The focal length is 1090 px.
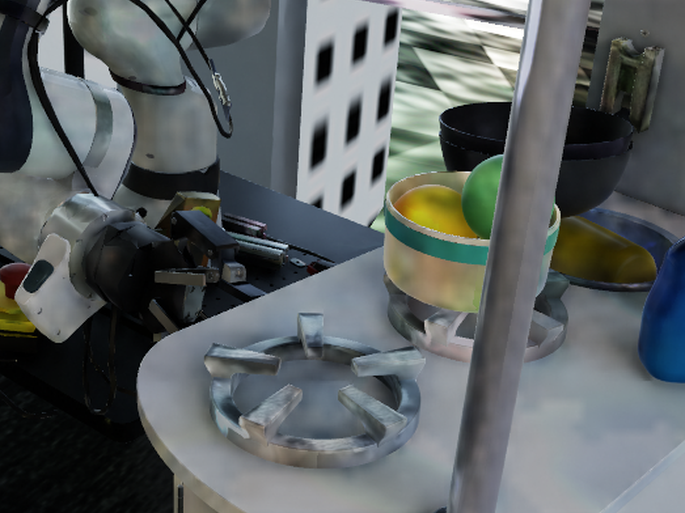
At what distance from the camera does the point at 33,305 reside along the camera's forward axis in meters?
0.92

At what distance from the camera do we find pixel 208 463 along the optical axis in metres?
0.62

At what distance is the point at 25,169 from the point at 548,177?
0.60 metres

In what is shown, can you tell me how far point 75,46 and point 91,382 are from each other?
772mm

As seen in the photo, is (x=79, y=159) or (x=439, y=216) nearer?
(x=439, y=216)

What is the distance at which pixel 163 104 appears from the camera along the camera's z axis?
4.259ft

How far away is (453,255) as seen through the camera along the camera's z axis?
71.9 cm

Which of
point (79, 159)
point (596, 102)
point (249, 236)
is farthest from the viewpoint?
point (249, 236)

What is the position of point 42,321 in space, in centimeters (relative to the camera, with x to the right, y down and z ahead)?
(-25.5, 5.5, 93.0)

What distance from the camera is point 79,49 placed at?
1817 millimetres

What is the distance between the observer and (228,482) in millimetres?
606

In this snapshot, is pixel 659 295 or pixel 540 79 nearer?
pixel 540 79

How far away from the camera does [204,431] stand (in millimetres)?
647

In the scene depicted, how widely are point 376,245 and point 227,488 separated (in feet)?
3.36

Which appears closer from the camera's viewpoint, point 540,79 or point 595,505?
point 540,79

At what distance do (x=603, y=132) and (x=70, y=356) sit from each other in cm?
67.0

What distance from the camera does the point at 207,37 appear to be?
1.30 meters

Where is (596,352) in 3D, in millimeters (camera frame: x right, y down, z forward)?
(179, 68, 763)

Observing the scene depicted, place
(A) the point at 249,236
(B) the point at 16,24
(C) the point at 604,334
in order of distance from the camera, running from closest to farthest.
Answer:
(C) the point at 604,334, (B) the point at 16,24, (A) the point at 249,236

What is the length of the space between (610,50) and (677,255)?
0.34 m

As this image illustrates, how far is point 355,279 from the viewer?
2.748 feet

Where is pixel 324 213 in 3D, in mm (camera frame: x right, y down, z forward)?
(-28, -66, 1692)

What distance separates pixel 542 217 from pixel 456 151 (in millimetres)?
450
